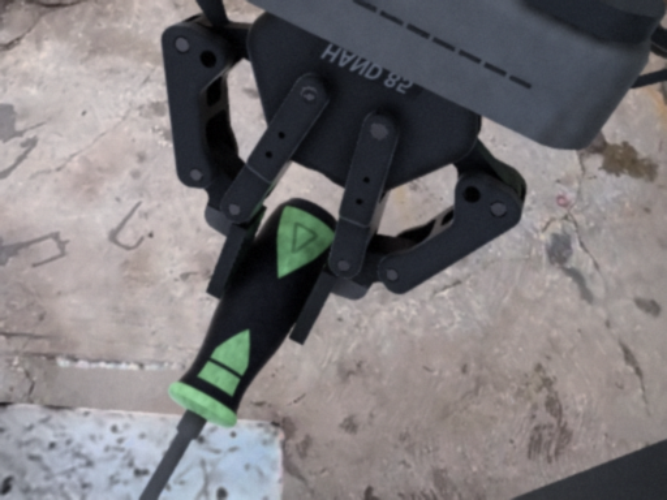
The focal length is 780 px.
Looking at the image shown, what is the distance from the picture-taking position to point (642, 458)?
0.627 meters

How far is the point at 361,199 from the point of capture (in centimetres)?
27.0

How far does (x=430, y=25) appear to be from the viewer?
0.158 metres

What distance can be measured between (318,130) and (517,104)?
114 millimetres

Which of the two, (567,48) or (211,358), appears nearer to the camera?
(567,48)

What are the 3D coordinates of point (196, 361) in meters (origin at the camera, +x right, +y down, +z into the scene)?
(-0.053, 0.043, 0.302)

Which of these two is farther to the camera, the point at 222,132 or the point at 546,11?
the point at 222,132

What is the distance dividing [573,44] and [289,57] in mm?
124

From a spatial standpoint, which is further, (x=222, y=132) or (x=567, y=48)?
(x=222, y=132)

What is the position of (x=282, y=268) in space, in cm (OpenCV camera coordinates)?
(-2.0, 0.7, 30.8)

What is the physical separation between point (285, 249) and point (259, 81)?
73 millimetres

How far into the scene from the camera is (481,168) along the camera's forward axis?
0.263 meters

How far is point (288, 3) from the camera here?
0.165 meters

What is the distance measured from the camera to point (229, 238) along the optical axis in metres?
0.298

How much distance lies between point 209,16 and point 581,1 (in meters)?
0.148

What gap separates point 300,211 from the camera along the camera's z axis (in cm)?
31.8

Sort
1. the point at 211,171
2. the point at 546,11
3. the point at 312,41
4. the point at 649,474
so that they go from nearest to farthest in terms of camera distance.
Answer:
the point at 546,11
the point at 312,41
the point at 211,171
the point at 649,474

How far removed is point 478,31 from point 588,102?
0.087 ft

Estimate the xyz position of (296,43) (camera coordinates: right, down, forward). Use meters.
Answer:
(-0.012, -0.067, 0.254)

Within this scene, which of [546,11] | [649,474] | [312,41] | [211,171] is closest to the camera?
[546,11]

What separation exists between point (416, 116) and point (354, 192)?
1.29 inches

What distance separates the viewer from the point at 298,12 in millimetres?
165

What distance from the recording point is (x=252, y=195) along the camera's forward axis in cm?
28.2
